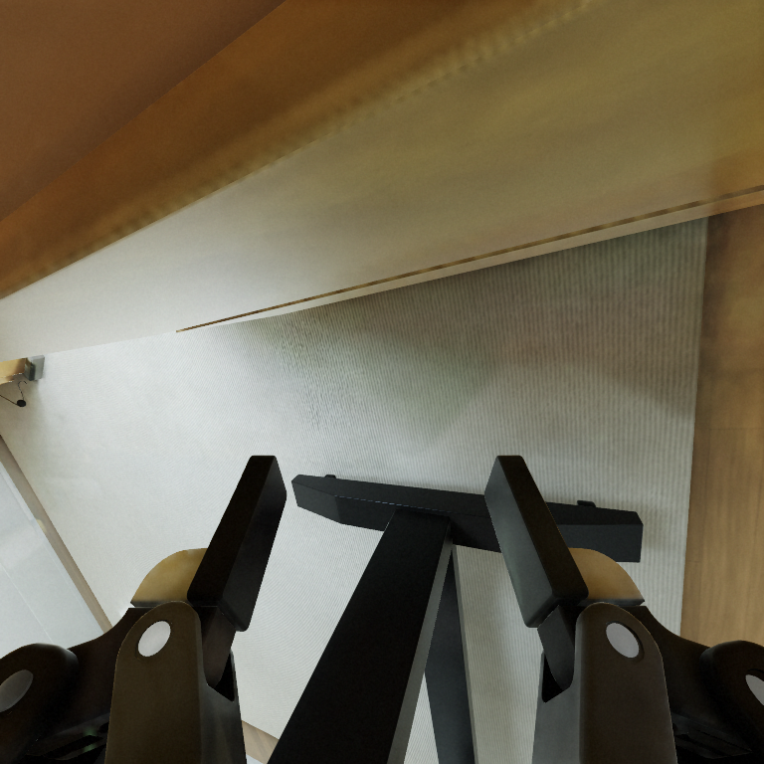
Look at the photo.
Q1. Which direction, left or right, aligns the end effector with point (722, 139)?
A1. Right

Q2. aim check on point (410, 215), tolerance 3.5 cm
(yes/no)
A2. No

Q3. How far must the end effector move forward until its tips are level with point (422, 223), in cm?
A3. 2.1 cm

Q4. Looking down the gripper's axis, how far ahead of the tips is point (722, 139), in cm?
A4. 1.2 cm

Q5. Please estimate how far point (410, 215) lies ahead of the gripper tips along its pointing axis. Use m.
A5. 0.010 m

